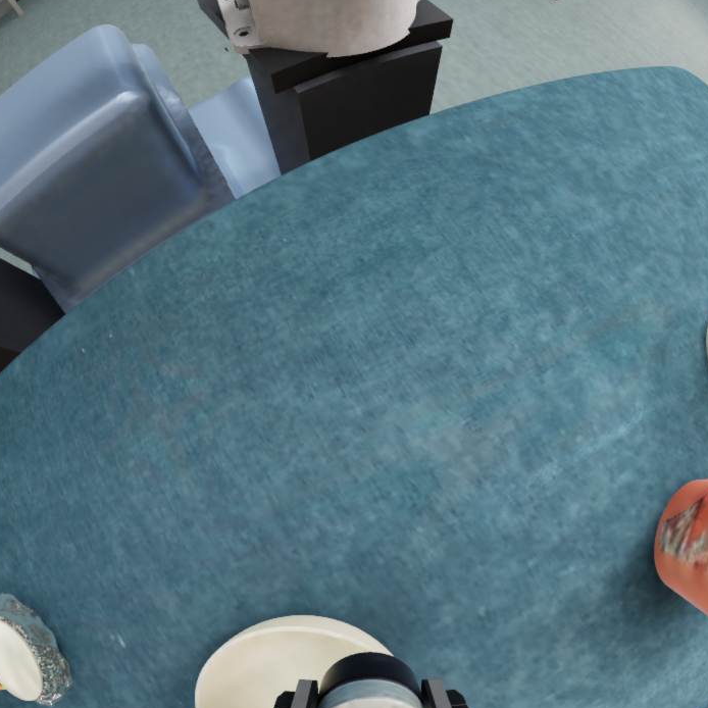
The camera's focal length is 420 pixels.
From the lens, the white handled utensil at pixel (9, 633) is about 0.18 metres away.
From the lens, the surface at (287, 538) is about 0.23 metres away.
Between the surface at (95, 92) and the surface at (671, 699), the lens is nearest to the surface at (671, 699).
The distance from the white handled utensil at pixel (9, 633) to the surface at (272, 573) is 0.22 metres.
The vector from the surface at (642, 417) to the surface at (217, 664) has a length of 0.30 metres.
